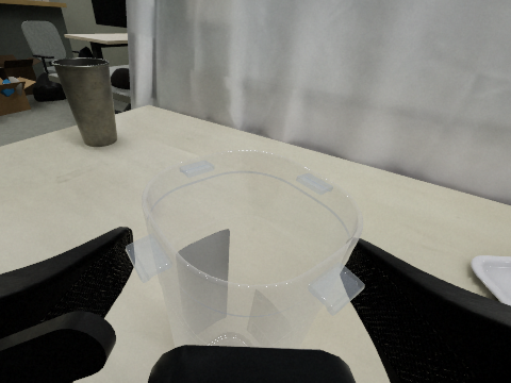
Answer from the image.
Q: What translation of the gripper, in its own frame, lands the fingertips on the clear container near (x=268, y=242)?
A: Right 1.8 cm, down 1.4 cm, forward 3.1 cm
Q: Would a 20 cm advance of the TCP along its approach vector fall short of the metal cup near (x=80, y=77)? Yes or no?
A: Yes
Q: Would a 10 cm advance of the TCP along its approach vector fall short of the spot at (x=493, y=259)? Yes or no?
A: Yes
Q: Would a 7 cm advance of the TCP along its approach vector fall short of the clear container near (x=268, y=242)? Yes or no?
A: No
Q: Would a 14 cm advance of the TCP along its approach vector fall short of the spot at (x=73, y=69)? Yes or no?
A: Yes
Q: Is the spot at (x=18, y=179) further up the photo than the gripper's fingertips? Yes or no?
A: Yes
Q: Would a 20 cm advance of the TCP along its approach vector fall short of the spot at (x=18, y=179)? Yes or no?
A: Yes
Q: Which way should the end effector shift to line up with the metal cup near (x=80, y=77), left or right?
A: Left
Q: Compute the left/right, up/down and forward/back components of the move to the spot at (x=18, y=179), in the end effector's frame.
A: Left 33.4 cm, down 4.5 cm, forward 26.5 cm
